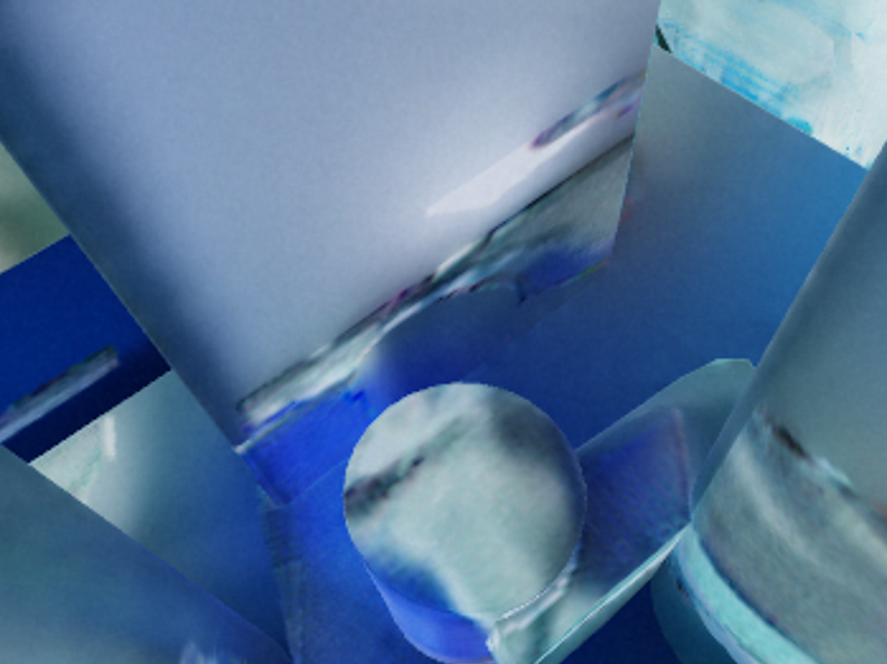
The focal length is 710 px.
the short round cylinder at (466, 502) physical width (centimetres): 4.5
the short round cylinder at (466, 502) depth (centimetres): 13.1
